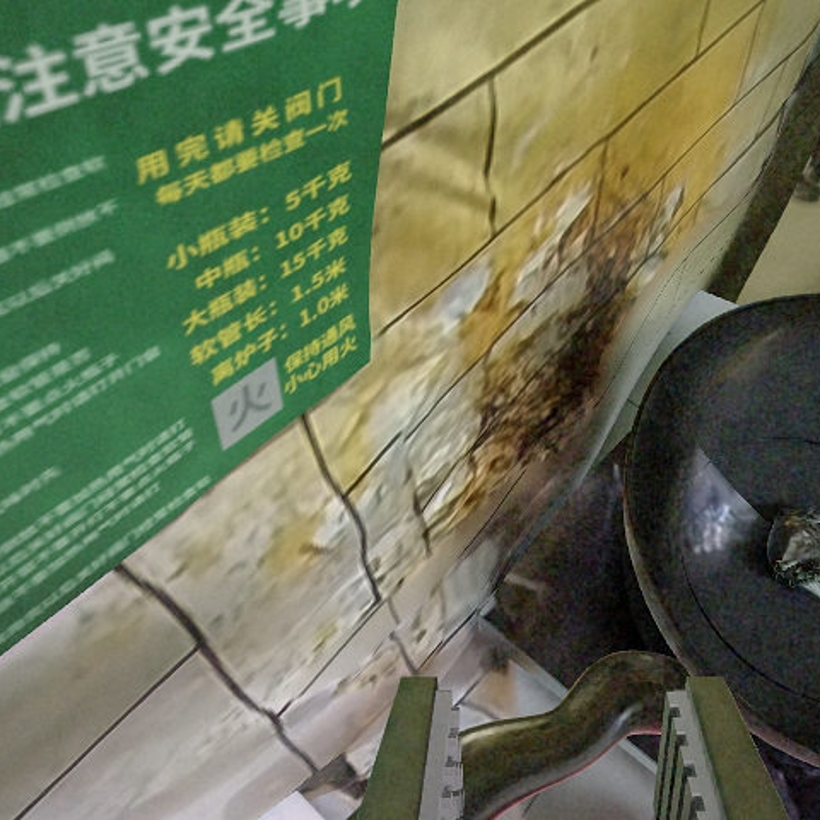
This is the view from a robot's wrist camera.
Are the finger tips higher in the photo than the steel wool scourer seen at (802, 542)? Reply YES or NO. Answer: NO.
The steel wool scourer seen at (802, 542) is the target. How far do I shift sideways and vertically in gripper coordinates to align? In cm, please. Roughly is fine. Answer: It's 16 cm to the right and 16 cm down in the gripper's frame.
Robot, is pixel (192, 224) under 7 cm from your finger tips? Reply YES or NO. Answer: NO.
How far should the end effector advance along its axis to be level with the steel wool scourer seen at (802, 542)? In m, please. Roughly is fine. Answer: Estimated 0.28 m.
